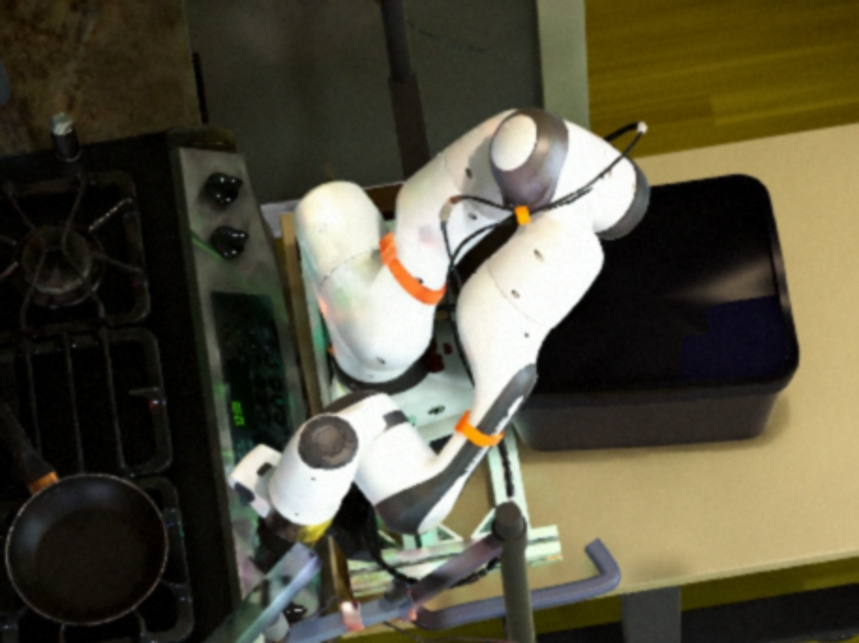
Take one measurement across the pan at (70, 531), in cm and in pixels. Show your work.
Real span ≈ 17.0 cm
Edges: (15, 587), (89, 474)
Span in the image = √((89 − 15)² + (587 − 474)²) = 135 px
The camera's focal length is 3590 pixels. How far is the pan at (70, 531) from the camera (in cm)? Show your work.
Distance from the camera = focal length × real span / span in the image = 3590 × 17.0 / 135 = 452.1 cm
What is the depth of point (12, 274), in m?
4.71
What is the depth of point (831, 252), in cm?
477.7
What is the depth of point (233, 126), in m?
5.45
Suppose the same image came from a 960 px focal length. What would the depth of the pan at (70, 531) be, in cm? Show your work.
Distance from the camera = focal length × real span / span in the image = 960 × 17.0 / 135 = 120.9 cm
